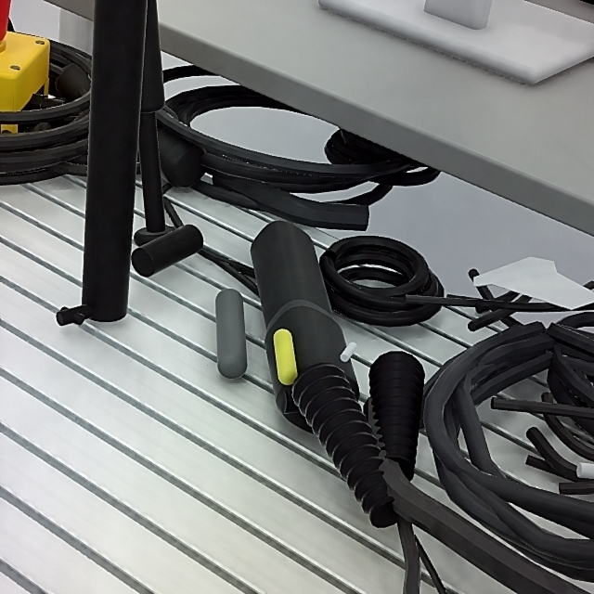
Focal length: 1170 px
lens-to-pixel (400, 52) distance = 84.2 centimeters
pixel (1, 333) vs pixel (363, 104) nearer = Pixel (1, 333)
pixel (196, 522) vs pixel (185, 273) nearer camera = Pixel (196, 522)
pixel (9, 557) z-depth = 47.7 centimeters
